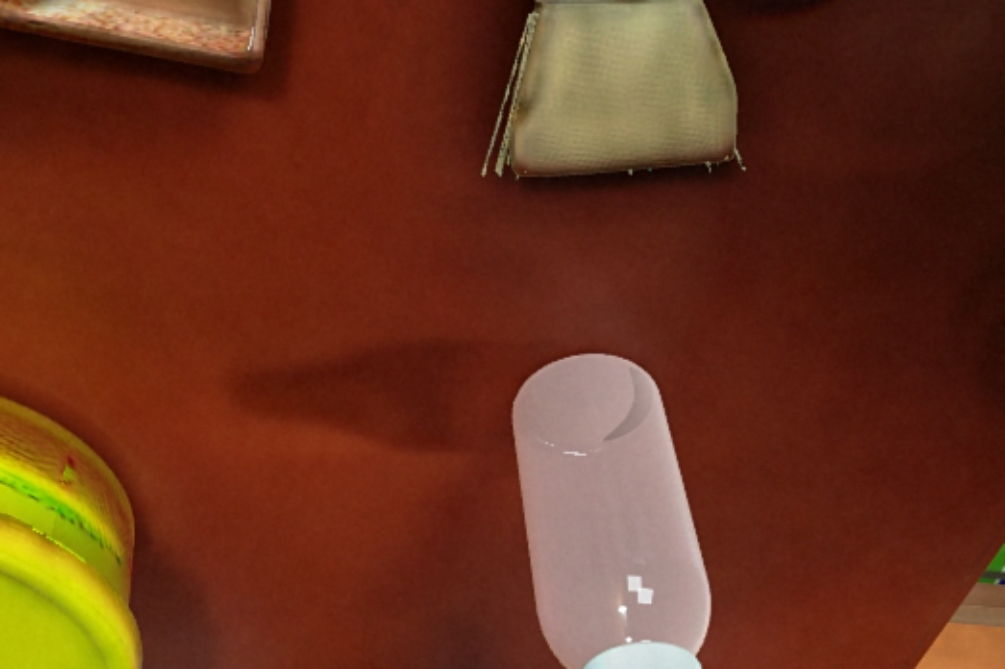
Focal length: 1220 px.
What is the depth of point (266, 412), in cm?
25.4
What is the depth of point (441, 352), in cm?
24.4
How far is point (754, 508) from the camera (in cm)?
28.1
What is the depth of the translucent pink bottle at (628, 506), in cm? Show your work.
True size: about 3.0 cm
Endpoints: (526, 523), (685, 497)
Size in the image = sqrt((685 - 526)^2 + (523 - 497)^2) = 161 px
Depth = focal length * true size / size in the image = 1220 * 3.0 / 161 = 22.7 cm
